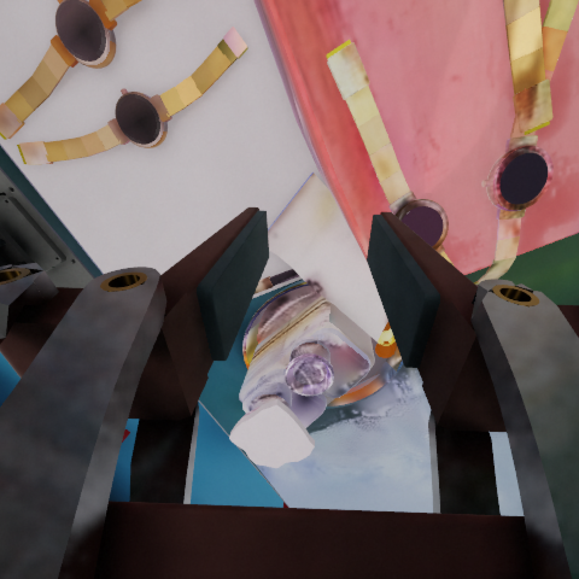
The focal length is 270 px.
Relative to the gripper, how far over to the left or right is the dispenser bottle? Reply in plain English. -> It comes to 1.8 cm to the left.
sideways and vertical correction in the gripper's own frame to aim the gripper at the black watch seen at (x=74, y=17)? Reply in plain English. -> Go 17.5 cm to the left and 10.6 cm up.
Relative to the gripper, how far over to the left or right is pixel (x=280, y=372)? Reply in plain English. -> It comes to 3.2 cm to the left.
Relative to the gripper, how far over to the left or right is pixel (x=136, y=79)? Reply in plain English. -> It comes to 14.6 cm to the left.
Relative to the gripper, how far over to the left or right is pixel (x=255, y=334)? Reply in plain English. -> It comes to 7.1 cm to the left.
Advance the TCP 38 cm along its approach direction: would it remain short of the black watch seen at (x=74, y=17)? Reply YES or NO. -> NO.
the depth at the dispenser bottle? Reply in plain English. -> Roughly 19.7 cm from the viewpoint.
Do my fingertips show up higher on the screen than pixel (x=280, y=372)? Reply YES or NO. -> YES.
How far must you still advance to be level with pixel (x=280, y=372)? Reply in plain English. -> 5.6 cm more.
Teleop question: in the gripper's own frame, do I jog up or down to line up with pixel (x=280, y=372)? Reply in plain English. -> For pointing at pixel (x=280, y=372), the required vertical shift in the gripper's frame is down.
